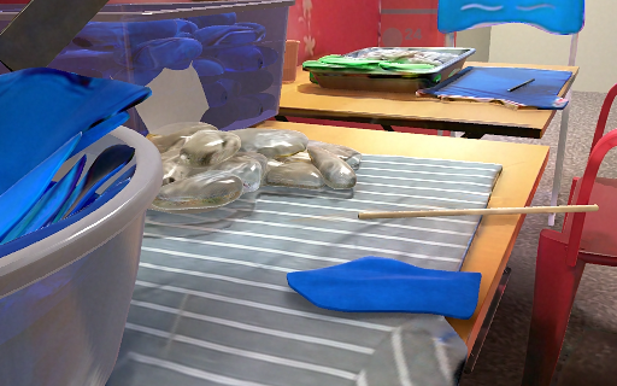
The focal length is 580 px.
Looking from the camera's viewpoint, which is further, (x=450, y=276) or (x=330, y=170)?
(x=330, y=170)

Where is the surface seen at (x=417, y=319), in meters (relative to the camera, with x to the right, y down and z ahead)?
(0.054, 0.062, 0.285)

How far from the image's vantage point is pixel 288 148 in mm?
485

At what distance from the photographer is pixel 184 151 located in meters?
0.428

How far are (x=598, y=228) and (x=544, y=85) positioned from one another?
27.4 cm

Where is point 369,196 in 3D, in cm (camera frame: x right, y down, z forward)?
(4.7, 0.2, 44.9)

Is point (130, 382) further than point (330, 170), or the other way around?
point (330, 170)

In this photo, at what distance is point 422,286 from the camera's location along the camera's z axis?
299mm

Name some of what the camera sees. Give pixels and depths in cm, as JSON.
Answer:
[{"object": "clear plastic pouch", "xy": [216, 194], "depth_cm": 40.2}, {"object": "blue pouch", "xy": [368, 285], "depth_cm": 30.3}, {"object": "blue cloth", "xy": [464, 85], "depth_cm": 105.6}]

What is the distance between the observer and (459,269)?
13.10 inches

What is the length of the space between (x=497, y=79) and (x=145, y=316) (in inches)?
38.10

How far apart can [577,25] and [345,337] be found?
4.965 ft

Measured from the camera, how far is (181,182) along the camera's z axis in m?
0.407

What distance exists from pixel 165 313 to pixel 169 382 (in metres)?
0.059

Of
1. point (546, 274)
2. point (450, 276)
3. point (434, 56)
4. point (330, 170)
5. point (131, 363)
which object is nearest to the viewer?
point (131, 363)

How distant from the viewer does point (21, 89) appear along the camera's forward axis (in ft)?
0.913

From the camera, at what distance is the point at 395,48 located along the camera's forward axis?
4.356 ft

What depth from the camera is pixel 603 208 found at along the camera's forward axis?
3.390 ft
